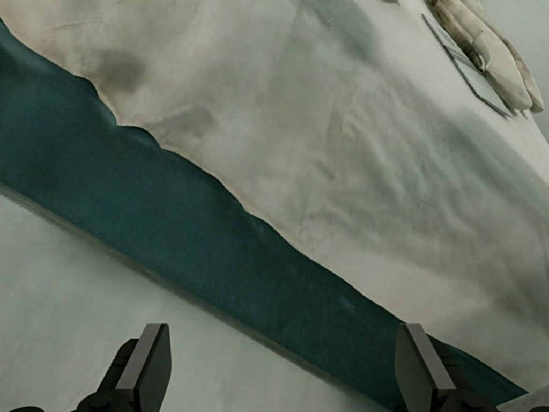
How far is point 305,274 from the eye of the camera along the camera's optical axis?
2.073 feet

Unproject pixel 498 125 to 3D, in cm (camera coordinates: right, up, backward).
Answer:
(30.8, 11.0, -66.0)

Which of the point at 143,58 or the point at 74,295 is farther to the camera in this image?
the point at 74,295

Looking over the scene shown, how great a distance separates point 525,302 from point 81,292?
1.891 ft

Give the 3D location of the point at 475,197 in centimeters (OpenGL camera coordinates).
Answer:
(22.7, 1.0, -54.1)

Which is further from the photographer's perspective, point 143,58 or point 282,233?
point 282,233

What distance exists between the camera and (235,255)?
2.050 feet

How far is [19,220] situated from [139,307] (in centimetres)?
19.0

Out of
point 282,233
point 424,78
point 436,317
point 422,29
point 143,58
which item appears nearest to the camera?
point 143,58

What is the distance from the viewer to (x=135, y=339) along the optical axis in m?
0.161

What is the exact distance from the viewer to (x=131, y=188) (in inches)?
22.72

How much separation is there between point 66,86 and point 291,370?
520mm

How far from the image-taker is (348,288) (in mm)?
637

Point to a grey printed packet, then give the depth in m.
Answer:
[465,64], 0.739 m

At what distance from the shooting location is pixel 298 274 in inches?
24.90

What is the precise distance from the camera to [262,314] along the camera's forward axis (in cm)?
69.4

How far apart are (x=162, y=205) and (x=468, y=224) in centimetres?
36.6

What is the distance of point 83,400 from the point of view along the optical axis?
0.125 m
